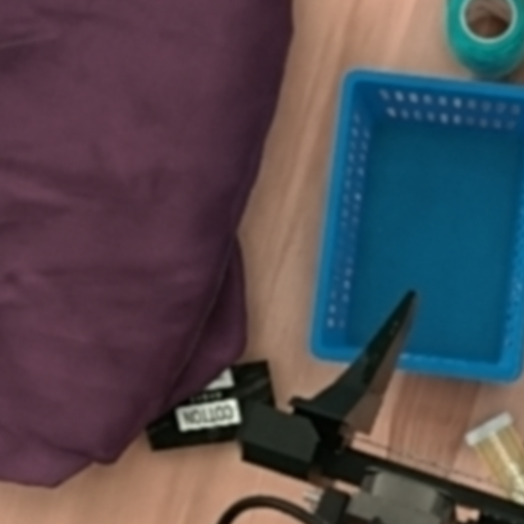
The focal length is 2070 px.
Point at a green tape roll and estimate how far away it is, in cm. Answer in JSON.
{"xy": [462, 14], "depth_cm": 109.3}
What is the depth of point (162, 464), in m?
1.140
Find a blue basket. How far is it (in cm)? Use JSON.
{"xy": [446, 246], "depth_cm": 113.4}
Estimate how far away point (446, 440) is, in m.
1.131
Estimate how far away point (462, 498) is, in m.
0.937
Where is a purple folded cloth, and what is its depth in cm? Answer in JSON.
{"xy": [92, 113], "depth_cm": 109.4}
